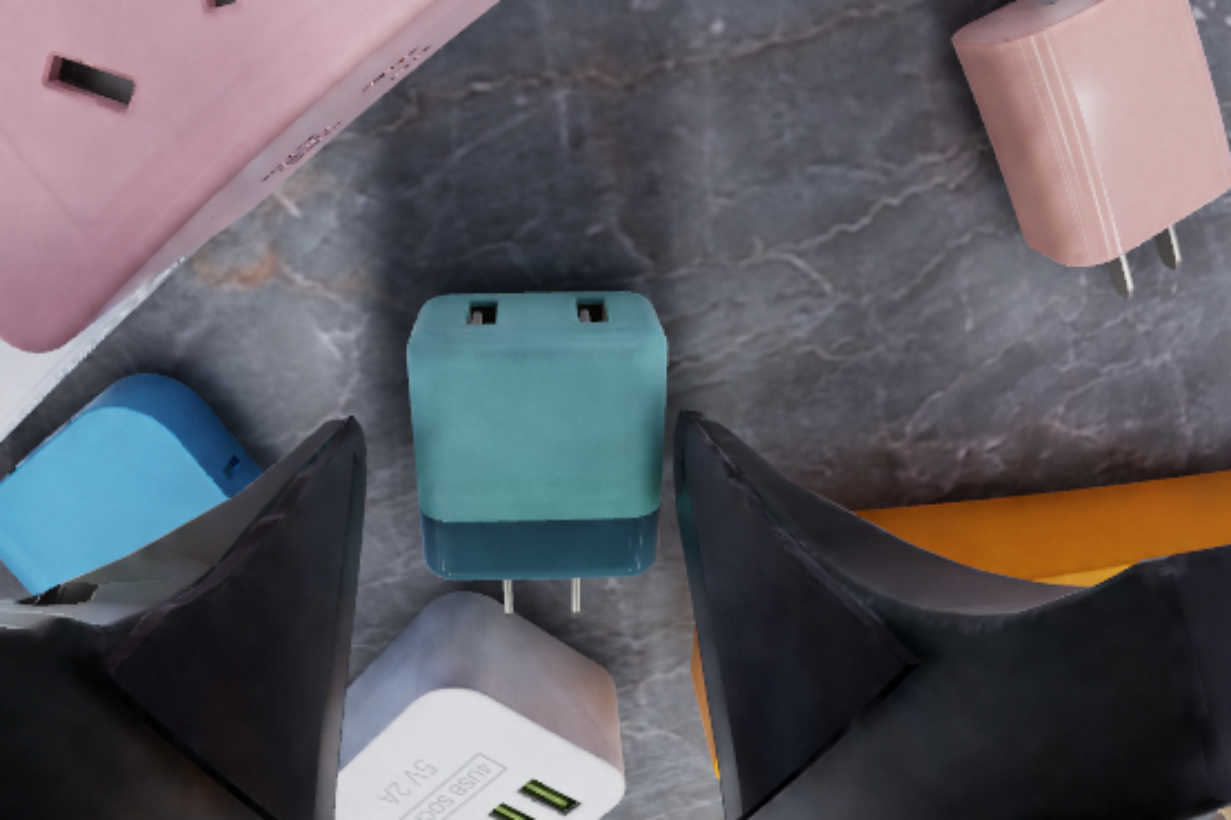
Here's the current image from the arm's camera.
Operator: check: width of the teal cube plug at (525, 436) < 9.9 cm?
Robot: Yes.
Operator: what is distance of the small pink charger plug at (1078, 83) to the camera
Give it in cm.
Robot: 12.1 cm.
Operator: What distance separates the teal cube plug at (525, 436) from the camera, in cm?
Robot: 14.1 cm.
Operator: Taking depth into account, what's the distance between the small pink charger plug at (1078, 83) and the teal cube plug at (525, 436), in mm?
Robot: 105 mm.
